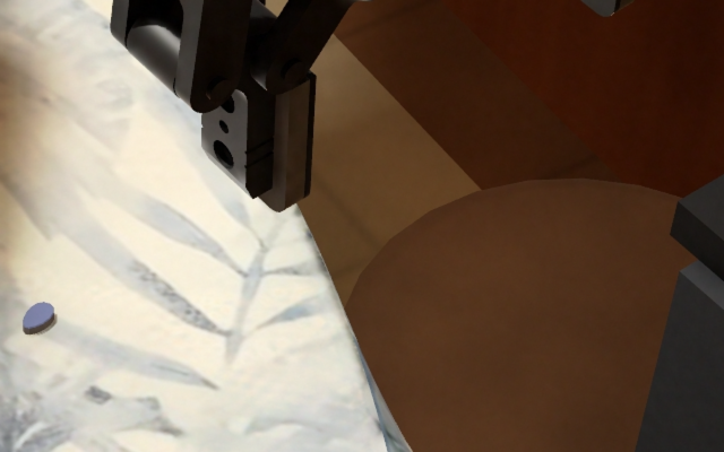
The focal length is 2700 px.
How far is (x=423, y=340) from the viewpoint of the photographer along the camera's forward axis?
1353 mm

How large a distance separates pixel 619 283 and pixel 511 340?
0.236 feet

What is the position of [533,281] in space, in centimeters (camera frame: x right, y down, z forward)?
(8.8, 2.9, 138.7)

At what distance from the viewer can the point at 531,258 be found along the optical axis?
1398 mm

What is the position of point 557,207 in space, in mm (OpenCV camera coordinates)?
(103, -10, 1425)

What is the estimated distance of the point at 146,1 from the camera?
49.8 centimetres

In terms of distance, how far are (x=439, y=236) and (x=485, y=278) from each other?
0.036 metres

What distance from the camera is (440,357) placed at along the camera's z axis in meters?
1.346

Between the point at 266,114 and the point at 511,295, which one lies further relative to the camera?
the point at 511,295

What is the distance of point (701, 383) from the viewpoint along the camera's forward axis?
0.998 m

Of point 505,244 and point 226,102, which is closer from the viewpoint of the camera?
point 226,102

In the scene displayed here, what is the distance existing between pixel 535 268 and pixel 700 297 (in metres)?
0.419

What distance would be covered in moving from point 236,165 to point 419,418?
79.7 cm

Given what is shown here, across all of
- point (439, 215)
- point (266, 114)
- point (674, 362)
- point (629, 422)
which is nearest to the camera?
point (266, 114)

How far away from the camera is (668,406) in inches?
40.26

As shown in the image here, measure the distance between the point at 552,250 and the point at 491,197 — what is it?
0.159 ft

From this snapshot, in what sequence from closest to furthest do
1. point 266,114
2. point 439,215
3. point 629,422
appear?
point 266,114 → point 629,422 → point 439,215

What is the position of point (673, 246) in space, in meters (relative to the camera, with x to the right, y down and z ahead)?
(0.163, 0.011, 1.412)

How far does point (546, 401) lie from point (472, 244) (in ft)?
0.357

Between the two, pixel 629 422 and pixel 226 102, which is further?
pixel 629 422

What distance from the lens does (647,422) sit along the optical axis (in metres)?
1.038

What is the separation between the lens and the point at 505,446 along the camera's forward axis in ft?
4.300

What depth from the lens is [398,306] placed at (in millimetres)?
1368
